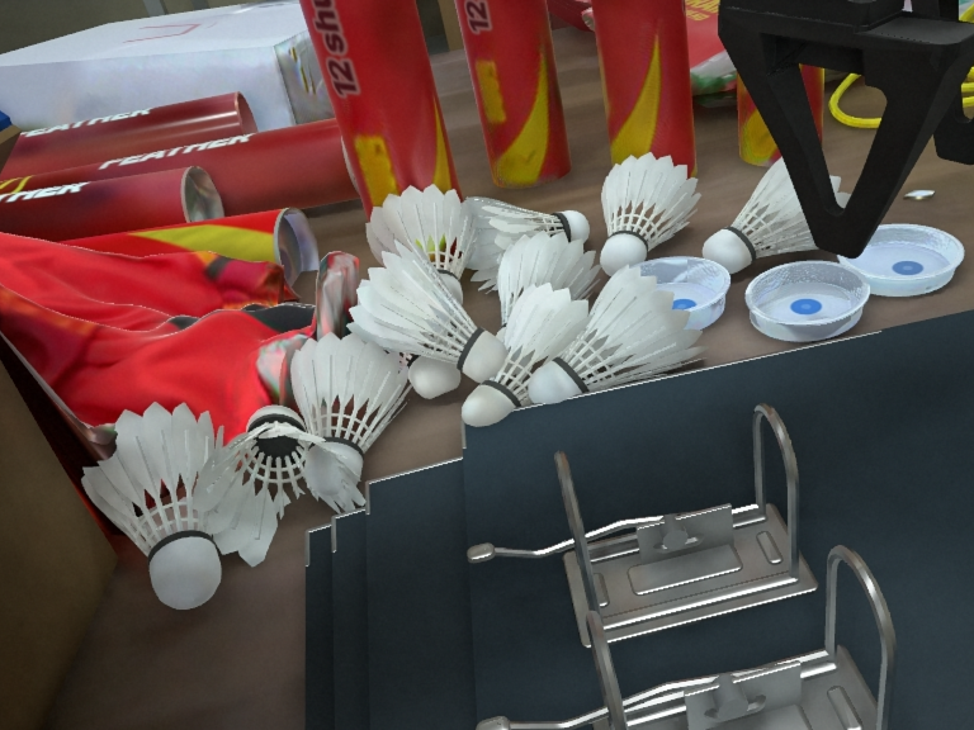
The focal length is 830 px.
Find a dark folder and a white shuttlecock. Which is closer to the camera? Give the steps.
Dark folder: at (435, 560), depth ≈ 31.8 cm
White shuttlecock: at (544, 322), depth ≈ 39.9 cm
Depths: 31.8 < 39.9
Answer: dark folder
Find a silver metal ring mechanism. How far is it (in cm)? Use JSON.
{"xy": [724, 544], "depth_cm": 29.5}
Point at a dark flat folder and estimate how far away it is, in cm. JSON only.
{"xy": [318, 563], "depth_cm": 33.4}
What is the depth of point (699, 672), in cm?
25.9
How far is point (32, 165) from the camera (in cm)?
69.2
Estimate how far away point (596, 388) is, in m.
0.399
